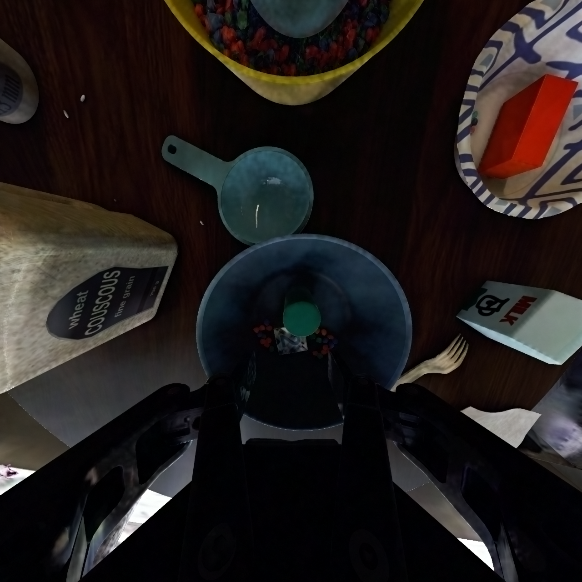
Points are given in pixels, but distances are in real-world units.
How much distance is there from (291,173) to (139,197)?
15.6 centimetres

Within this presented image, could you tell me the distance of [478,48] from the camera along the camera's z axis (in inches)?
6.20

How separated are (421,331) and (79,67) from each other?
0.43 meters

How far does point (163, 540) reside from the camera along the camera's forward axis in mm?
35

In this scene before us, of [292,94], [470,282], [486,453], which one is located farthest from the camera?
[470,282]

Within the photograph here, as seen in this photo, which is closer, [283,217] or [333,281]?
[283,217]

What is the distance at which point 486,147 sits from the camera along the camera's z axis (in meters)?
0.17

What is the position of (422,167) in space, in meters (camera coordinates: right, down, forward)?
(0.130, -0.122, 0.178)

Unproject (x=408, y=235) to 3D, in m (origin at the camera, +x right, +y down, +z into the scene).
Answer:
(0.125, -0.059, 0.192)

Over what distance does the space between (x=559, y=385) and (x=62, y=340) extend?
4.408 feet

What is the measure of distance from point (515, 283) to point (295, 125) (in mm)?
291

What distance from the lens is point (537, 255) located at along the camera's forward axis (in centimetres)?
19.7

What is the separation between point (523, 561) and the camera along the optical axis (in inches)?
1.42

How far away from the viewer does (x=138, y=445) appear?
0.07 metres

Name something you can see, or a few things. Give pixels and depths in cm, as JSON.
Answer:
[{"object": "small multicoloured pellets", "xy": [266, 52], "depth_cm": 13.0}, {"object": "teal measuring cup", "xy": [283, 191], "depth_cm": 17.3}, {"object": "yellow bowl", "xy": [405, 8], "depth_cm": 11.0}, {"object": "red block", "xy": [505, 152], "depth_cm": 15.4}]

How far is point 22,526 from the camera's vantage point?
3.6cm

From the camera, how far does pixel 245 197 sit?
6.84 inches

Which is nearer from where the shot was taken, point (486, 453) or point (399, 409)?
point (486, 453)
